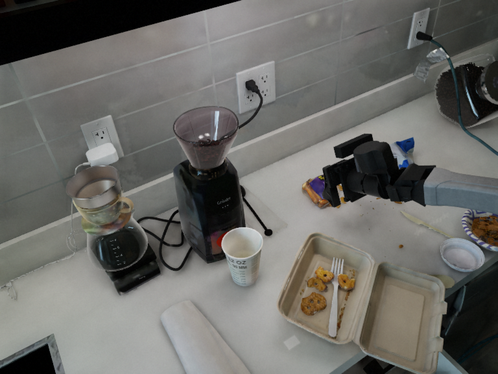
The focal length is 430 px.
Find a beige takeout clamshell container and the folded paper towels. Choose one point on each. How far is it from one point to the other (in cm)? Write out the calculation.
Beige takeout clamshell container: at (410, 315), depth ~ 88.3 cm
Folded paper towels: at (205, 349), depth ~ 84.0 cm
Difference in the image plane ~ 42.0 cm
Depth difference = 88.3 - 84.0 = 4.3 cm
Total distance = sqrt(difference in the image plane**2 + depth difference**2) = sqrt(42.0**2 + 4.3**2) = 42.2 cm
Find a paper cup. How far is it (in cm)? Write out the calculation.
Pixel: (250, 243)
Opposite edges: (242, 227), (242, 286)
Size in the image = 286 - 227 = 59 px
True size ~ 13.5 cm
Distance from the camera = focal length * true size / size in the image = 430 * 13.5 / 59 = 98.4 cm
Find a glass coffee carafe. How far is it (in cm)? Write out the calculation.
Pixel: (115, 252)
Opposite edges: (66, 242), (138, 223)
Size in the image = sqrt((138 - 66)**2 + (242 - 223)**2) = 74 px
True size ~ 16.0 cm
Distance from the camera = focal length * true size / size in the image = 430 * 16.0 / 74 = 93.0 cm
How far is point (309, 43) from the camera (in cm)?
114.8
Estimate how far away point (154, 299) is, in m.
0.959
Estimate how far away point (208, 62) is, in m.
1.011
